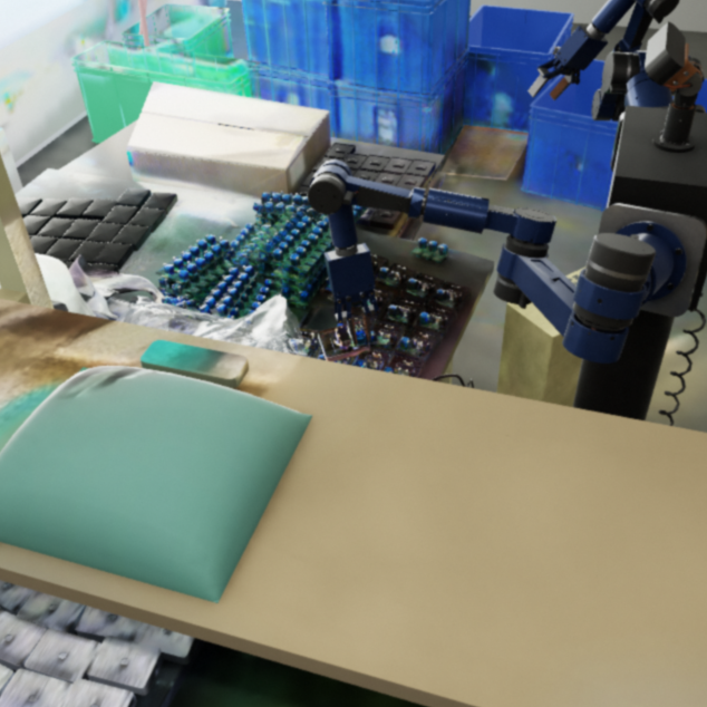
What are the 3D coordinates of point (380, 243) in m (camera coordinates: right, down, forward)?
(0.072, -0.291, 2.127)

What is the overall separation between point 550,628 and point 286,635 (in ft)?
0.909

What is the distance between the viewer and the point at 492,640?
2.726ft

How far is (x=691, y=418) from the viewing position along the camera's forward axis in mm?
2651

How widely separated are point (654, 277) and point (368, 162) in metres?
1.456

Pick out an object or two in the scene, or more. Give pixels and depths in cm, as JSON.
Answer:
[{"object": "bag", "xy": [162, 516], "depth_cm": 87.3}, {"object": "cardboard box", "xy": [209, 148], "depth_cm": 235.9}]

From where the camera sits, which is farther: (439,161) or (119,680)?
(439,161)

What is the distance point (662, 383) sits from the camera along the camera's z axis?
9.140ft

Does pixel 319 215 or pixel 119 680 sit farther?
pixel 319 215

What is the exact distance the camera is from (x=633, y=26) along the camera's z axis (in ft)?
5.785

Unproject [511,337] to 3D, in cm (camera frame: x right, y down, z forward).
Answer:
(44.7, -4.6, 227.1)

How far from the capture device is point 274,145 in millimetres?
2354

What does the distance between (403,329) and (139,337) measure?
28.84 inches

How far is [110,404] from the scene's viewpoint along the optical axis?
965 mm

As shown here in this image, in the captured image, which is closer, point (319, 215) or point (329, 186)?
point (329, 186)

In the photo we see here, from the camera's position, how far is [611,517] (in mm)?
944

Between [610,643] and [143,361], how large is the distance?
2.350ft

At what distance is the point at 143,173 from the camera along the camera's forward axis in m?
2.409
